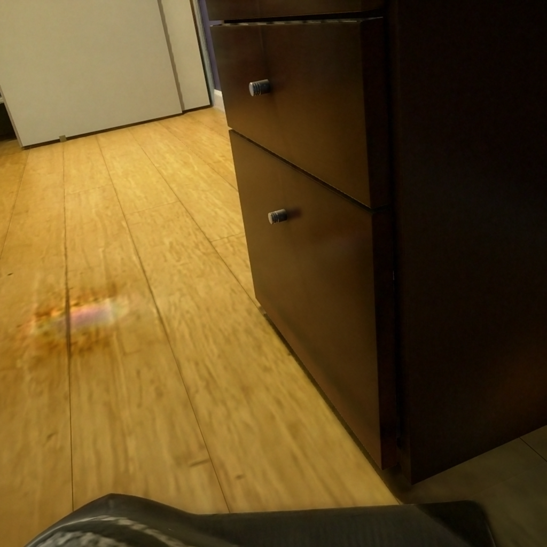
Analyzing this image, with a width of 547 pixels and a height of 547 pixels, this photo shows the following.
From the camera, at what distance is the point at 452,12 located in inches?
11.75

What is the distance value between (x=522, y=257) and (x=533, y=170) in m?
0.069

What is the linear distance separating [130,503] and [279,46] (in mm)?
399

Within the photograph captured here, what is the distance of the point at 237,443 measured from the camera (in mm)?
540

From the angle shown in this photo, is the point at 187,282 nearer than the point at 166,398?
No

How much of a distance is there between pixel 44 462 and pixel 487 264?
48.6 centimetres

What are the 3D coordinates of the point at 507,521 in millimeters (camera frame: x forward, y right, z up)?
(422, 189, -201)

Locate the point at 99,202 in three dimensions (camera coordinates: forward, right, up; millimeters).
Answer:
(1365, -457, 187)

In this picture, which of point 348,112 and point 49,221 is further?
point 49,221

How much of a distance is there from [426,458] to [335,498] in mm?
88

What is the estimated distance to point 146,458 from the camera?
0.540m

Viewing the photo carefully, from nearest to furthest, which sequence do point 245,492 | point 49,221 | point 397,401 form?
1. point 397,401
2. point 245,492
3. point 49,221

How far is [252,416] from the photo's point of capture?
1.877ft

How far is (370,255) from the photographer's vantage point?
36.4 centimetres

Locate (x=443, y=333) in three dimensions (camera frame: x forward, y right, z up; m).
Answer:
(0.401, 0.131, -0.046)

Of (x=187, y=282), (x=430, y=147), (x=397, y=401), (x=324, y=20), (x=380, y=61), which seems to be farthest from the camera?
(x=187, y=282)

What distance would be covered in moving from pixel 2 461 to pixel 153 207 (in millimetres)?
782

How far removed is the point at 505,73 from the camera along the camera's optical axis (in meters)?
0.327

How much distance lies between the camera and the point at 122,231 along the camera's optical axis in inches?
45.06

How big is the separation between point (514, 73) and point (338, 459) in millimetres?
362

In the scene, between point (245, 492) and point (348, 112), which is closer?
point (348, 112)

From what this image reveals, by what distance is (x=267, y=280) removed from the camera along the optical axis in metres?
0.656

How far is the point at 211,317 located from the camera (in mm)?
770
